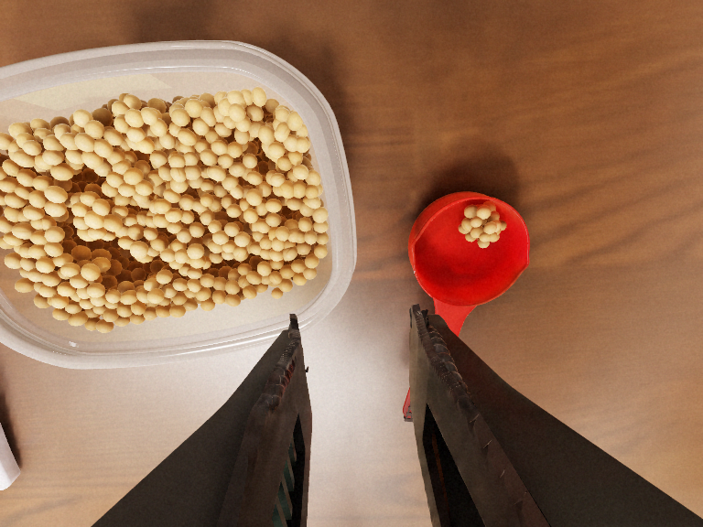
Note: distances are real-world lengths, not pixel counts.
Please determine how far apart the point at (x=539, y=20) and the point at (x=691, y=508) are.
44.6cm

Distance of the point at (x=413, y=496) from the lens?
31.9cm

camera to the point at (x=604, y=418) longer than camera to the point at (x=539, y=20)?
yes

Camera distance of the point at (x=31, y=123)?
14.9cm

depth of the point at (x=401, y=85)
19.4cm

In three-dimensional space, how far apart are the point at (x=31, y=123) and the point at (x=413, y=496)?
36.0cm

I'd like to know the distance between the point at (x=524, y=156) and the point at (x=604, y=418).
22.8cm

